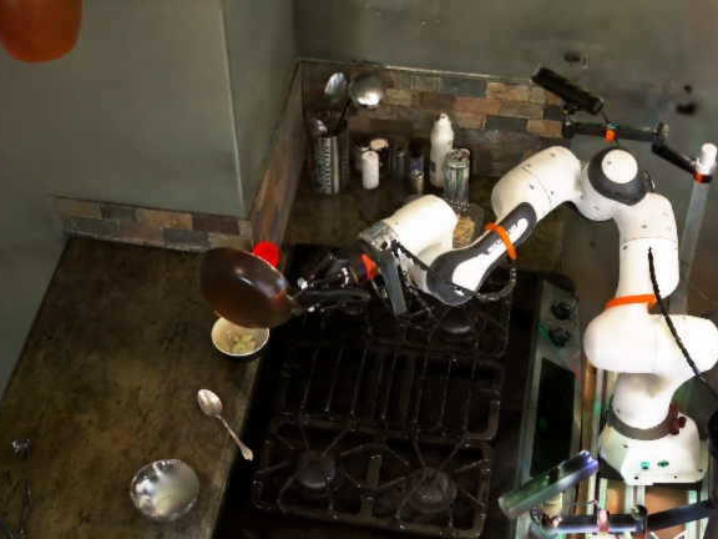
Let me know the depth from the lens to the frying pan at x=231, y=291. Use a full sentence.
Relative to the camera, the frying pan at x=231, y=291 sits at a depth of 2.60 m.
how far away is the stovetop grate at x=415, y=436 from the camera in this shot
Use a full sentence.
Measured from the camera, the stovetop grate at x=415, y=436 is 2.83 m away.
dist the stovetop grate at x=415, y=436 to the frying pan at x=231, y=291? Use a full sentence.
In the real scene, the stovetop grate at x=415, y=436 and the frying pan at x=231, y=291 are separated by 0.51 m, point to point.
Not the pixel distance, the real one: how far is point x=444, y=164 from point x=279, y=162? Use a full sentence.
From point x=444, y=164 to point x=279, y=162 it is 0.39 m.
